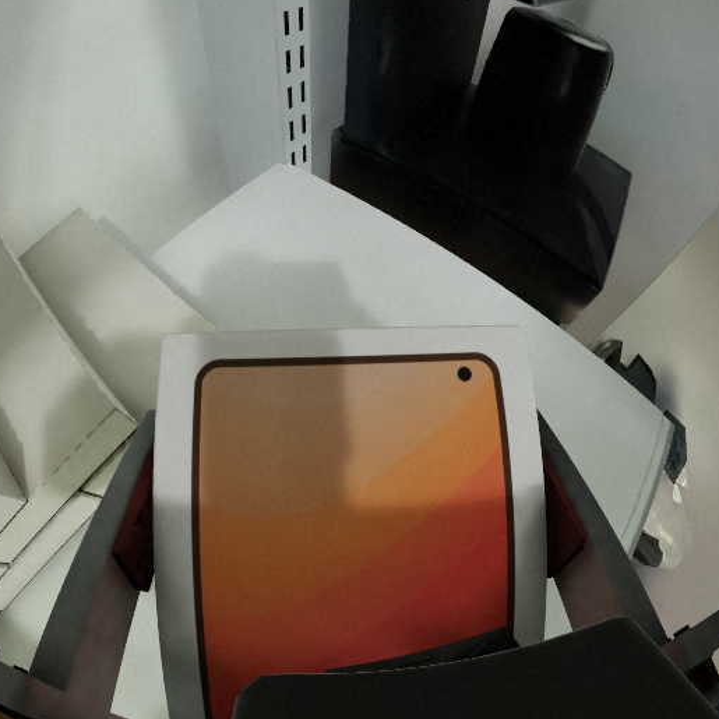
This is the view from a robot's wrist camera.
What margin of depth does the surface at [80, 453] have over the surface at [327, 578]? Give it in cm. Say it as you would aloud.
Seven centimetres.

What margin of depth does the black coffee machine at [394, 78] have over the surface at [461, 420]? Give it in cm. Say it as you would aloud.
Twenty-five centimetres.

Depth reading at the surface at [485, 492]? Give it in cm. Say it as you would aloud.
Seven centimetres.

Depth to the surface at [299, 613], please. Give it in cm. Say it as you would aloud.
Six centimetres.

How far into the scene is the surface at [254, 349], counting from the camera? Give it in cm. Say it as you would aloud.
Eight centimetres.

Camera-to-surface at [460, 383] range? Give it in cm. Say it as you would aloud.
Eight centimetres.

How far would I have to move to get from the black coffee machine at [394, 78] to the surface at [80, 453] in a straight line? Give it in cm. Say it as you would aloud.
Forty-one centimetres.

Please determine how far apart the surface at [461, 420] and the surface at [299, 613] are. Give it in cm. Say it as you would aloud.
Five centimetres.

